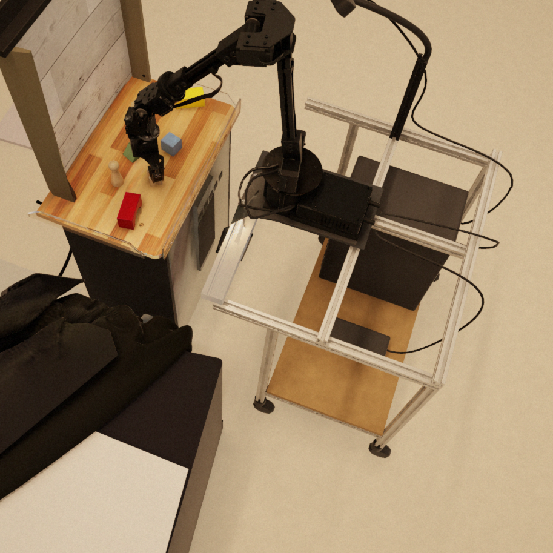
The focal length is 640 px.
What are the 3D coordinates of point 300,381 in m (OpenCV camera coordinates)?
(0.056, 0.241, 1.466)

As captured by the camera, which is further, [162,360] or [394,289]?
[394,289]

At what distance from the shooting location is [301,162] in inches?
45.57

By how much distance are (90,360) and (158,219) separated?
0.997 feet

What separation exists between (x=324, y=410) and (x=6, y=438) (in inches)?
27.27

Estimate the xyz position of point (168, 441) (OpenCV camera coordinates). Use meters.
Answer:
(-0.182, 0.276, 1.068)

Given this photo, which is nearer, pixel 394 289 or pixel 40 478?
pixel 40 478

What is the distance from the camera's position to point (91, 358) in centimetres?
105.5

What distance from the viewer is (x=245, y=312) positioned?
1150mm

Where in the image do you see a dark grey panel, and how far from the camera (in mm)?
(203,234), 1464 mm

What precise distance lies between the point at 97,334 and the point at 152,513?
306 mm

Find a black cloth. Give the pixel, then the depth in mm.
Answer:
(45,387), 1033 mm

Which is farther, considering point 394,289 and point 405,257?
point 394,289

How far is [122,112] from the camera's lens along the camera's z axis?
132.5 centimetres

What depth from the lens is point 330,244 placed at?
1.447m

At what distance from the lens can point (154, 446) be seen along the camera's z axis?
3.485ft

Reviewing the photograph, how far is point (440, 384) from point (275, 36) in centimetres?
62.2

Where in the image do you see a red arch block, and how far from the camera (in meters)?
(126,212), 1.175 meters

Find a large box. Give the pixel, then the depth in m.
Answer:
[61,536], 0.982 m

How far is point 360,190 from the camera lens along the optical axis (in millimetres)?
1179

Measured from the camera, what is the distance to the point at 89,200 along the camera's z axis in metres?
1.218
